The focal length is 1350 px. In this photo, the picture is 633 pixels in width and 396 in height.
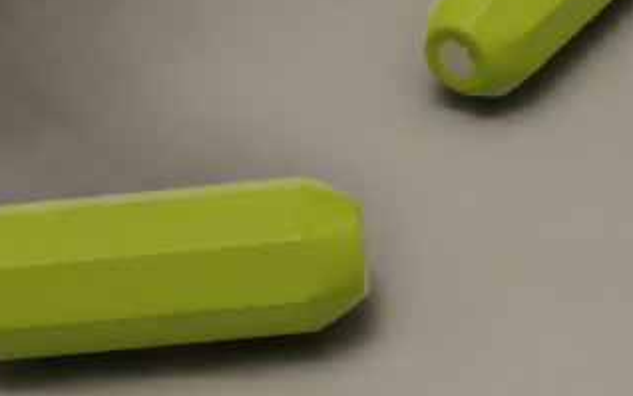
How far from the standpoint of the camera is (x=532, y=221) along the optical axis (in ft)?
0.571

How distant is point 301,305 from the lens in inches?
5.99

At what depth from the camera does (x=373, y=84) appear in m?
0.206

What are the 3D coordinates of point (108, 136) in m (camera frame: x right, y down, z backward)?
(-0.031, -0.009, -0.204)

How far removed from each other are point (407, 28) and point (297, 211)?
7.5cm

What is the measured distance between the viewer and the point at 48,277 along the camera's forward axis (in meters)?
0.153

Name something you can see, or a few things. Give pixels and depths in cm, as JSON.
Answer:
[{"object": "yellow green stick", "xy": [110, 263], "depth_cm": 15.2}]

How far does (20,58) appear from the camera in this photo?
22.8 cm

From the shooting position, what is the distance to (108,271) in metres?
0.152

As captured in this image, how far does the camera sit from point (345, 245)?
0.500 feet

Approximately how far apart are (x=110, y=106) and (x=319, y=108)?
3.4 cm

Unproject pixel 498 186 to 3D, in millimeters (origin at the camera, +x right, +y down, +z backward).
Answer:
(25, -2, -181)

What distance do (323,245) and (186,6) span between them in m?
0.095

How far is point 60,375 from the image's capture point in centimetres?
16.3
